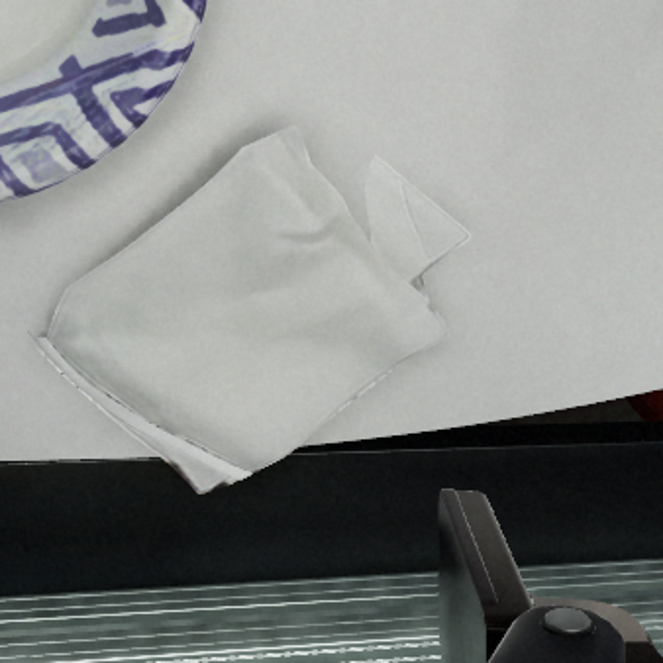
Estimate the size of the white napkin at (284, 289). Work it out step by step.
True size ≈ 13.2 cm
Edges: (117, 423), (414, 186)
Apparent size = √((414 − 117)² + (423 − 186)²) = 380 px
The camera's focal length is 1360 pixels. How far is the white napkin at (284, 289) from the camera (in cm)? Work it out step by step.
Depth = focal length × true size ÷ apparent size = 1360 × 13.2 ÷ 380 = 47.2 cm
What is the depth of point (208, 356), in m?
0.47
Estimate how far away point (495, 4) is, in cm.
44.6
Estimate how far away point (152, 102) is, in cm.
39.4
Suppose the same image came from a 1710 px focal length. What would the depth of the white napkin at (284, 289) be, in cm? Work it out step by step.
Depth = focal length × true size ÷ apparent size = 1710 × 13.2 ÷ 380 = 59.4 cm
